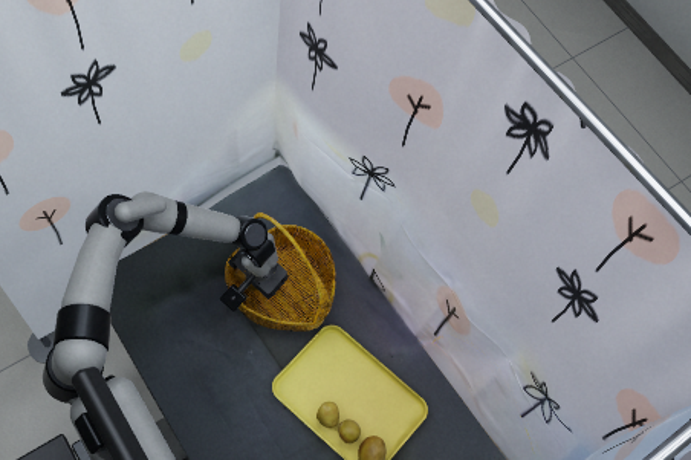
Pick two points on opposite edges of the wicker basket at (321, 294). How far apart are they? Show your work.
True span ≈ 24.6 cm
Edge pixels: (281, 330), (299, 226)
Span in pixels = √((299 − 281)² + (330 − 226)²) = 106 px
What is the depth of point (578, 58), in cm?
331.9
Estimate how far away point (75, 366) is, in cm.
139.9
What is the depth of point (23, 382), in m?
2.692
